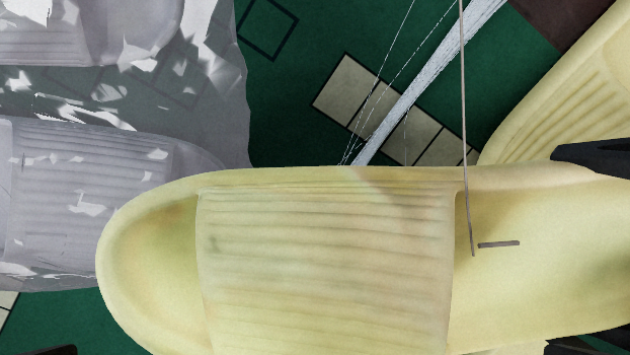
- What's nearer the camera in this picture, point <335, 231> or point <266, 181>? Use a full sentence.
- Comparing how far point <335, 231> and point <266, 181> are from the camera, the nearer is point <335, 231>.
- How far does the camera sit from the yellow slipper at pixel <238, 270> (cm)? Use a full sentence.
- Looking through the camera, the yellow slipper at pixel <238, 270> is about 11.8cm away.
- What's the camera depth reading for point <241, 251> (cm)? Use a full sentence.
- In camera coordinates, point <241, 251> has a depth of 11.7cm.
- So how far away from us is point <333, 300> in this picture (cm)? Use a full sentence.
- The camera is separated from point <333, 300> by 11.3cm.
